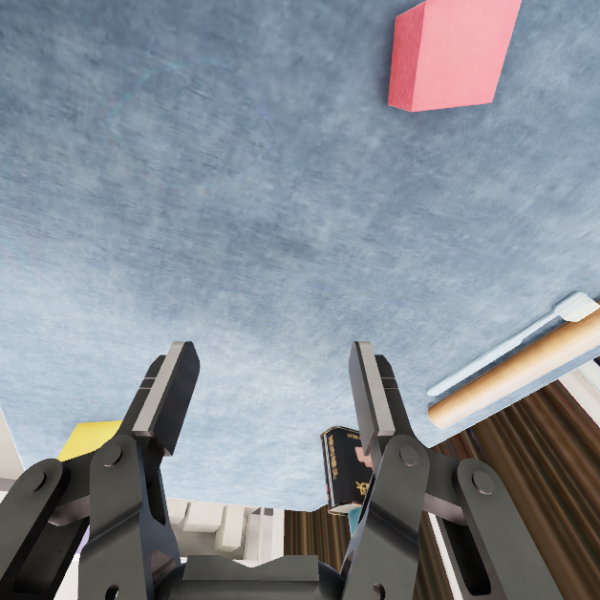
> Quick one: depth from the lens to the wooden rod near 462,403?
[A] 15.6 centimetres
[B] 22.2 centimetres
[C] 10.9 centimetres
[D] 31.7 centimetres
D
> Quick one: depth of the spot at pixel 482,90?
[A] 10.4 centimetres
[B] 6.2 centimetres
A
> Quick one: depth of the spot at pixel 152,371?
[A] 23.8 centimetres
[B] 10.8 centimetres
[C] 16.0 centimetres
B
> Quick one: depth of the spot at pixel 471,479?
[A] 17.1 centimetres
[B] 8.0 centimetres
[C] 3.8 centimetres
B
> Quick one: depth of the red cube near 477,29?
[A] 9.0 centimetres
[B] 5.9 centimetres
A
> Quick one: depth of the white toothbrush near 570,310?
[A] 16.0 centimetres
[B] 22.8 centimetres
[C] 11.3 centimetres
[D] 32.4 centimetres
B
